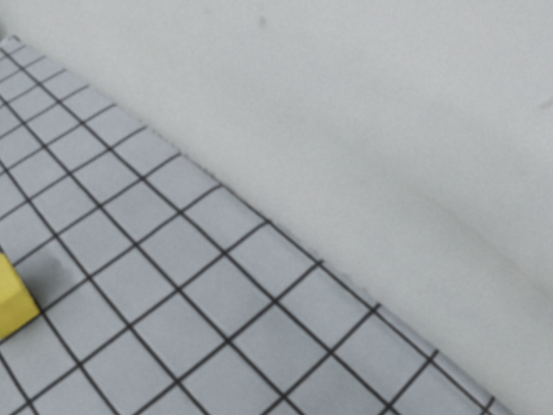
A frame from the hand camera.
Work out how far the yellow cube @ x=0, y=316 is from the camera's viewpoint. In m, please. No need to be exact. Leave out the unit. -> 0.24
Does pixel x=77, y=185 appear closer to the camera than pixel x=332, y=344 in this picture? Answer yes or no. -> no
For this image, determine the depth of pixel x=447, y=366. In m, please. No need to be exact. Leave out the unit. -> 0.27
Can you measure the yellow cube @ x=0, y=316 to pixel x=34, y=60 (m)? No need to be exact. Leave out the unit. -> 0.33
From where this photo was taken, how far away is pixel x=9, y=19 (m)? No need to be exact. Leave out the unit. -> 0.49
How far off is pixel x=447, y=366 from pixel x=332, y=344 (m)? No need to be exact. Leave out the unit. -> 0.07
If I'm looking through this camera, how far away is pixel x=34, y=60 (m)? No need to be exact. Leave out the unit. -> 0.46
